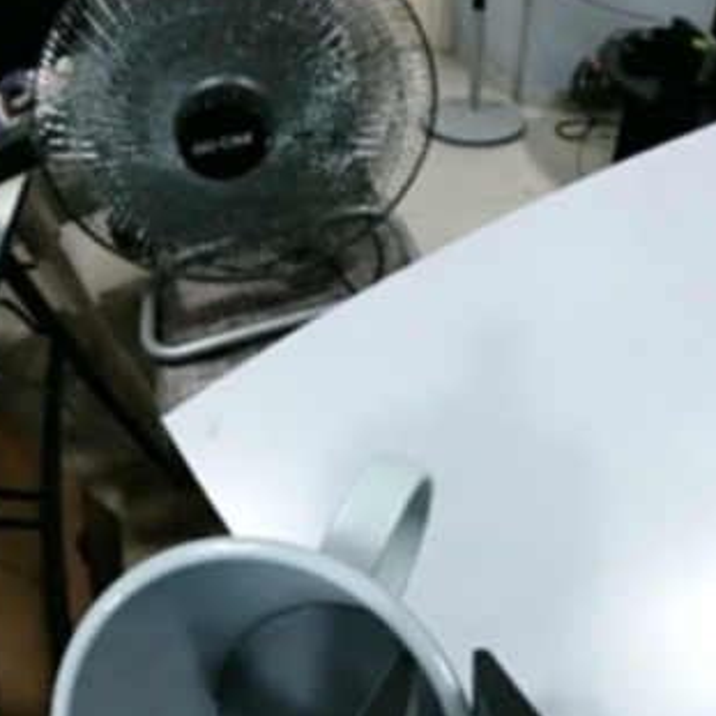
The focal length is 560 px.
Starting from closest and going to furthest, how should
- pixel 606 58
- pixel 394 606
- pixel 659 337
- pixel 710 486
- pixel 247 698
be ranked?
pixel 394 606 → pixel 247 698 → pixel 710 486 → pixel 659 337 → pixel 606 58

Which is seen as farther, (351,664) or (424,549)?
(424,549)

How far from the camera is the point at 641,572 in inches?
9.89

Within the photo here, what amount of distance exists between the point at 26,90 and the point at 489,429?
3.035 feet

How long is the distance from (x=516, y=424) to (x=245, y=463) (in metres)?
0.162

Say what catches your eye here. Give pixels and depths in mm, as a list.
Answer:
- electric fan (254, 139): 603 mm

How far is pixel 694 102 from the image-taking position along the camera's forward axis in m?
1.238

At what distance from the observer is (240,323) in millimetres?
833

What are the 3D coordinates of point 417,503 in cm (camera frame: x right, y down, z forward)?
(1.6, 3.9, 14.7)

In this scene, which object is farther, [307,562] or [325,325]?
[325,325]

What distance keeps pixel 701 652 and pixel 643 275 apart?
28.1cm

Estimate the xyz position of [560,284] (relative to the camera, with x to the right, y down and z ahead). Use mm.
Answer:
(146, -57, 390)

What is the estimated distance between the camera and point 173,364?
2.622ft

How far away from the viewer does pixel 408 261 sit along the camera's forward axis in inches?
33.92

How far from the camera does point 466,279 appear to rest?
1.318ft

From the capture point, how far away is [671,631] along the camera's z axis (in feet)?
0.747

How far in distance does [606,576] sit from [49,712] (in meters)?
0.791

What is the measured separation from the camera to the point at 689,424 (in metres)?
0.303
